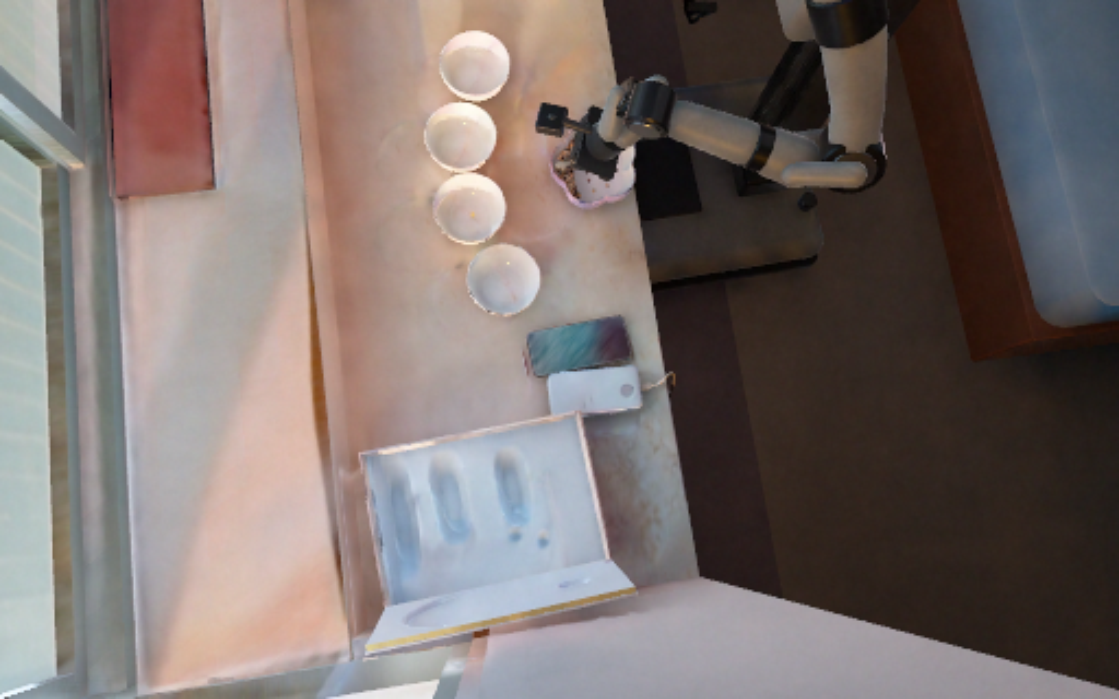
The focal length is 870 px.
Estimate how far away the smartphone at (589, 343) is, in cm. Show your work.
True size ~ 16.8 cm
Edge pixels: (529, 355), (629, 336)
Size in the image = sqrt((629 - 529)**2 + (355 - 336)**2) = 102 px
Distance = focal length * true size / size in the image = 870 * 16.8 / 102 = 143.3 cm
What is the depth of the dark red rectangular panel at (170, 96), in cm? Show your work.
True size ~ 14.2 cm
Edge pixels: (111, 100), (209, 94)
Size in the image = sqrt((209 - 111)**2 + (100 - 94)**2) = 98 px
Distance = focal length * true size / size in the image = 870 * 14.2 / 98 = 126.1 cm
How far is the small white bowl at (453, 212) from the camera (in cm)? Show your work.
True size ~ 11.7 cm
Edge pixels: (443, 182), (494, 233)
Size in the image = sqrt((494 - 443)**2 + (233 - 182)**2) = 72 px
Distance = focal length * true size / size in the image = 870 * 11.7 / 72 = 141.4 cm
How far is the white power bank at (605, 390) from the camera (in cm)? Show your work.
True size ~ 14.6 cm
Edge pixels: (549, 396), (639, 387)
Size in the image = sqrt((639 - 549)**2 + (396 - 387)**2) = 90 px
Distance = focal length * true size / size in the image = 870 * 14.6 / 90 = 141.1 cm
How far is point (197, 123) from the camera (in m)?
1.29
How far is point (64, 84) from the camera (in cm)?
123.4
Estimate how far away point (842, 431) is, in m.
2.19
